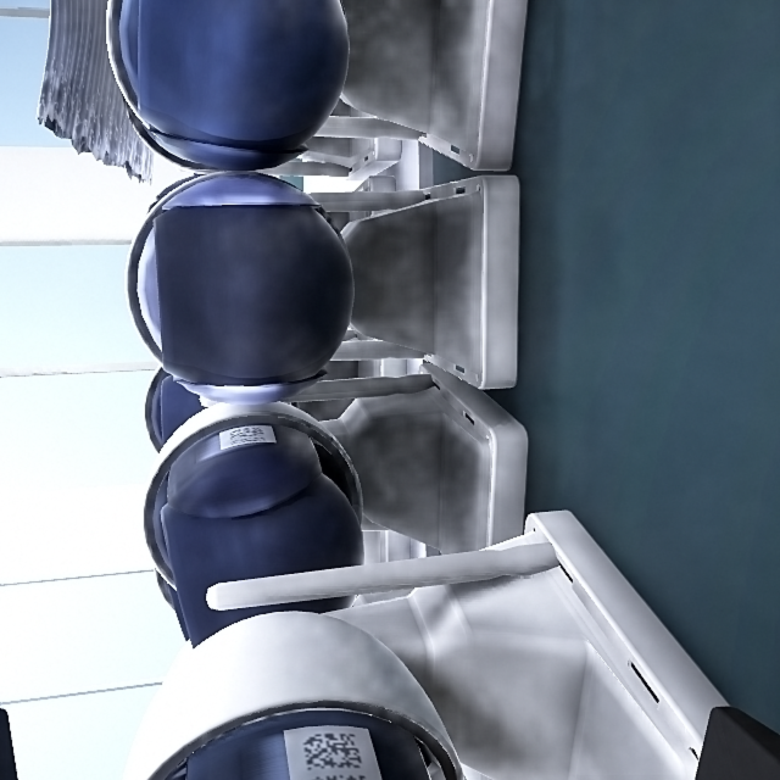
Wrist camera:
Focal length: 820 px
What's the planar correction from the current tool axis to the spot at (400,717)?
0.9 centimeters to the right and 11.1 centimeters down
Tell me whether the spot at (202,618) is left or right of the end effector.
Left
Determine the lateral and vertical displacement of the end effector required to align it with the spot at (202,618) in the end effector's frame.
7.3 centimeters to the left and 13.2 centimeters down
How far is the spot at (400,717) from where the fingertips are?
16.7 centimeters
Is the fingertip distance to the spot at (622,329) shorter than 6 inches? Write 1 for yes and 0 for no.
0
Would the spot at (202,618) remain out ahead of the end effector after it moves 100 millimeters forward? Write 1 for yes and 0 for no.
1
